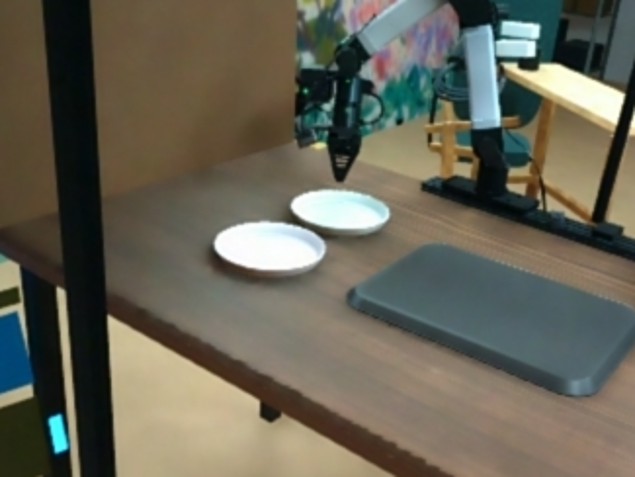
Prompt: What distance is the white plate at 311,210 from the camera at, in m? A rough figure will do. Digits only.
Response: 1.6

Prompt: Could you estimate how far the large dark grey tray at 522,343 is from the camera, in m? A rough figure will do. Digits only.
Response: 1.1

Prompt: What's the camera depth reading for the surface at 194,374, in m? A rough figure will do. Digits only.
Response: 2.4

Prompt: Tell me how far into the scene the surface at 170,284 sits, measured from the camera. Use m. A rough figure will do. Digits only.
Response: 1.3

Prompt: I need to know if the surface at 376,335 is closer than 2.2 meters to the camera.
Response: Yes.

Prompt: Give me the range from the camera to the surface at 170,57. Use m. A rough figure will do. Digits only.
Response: 1.6

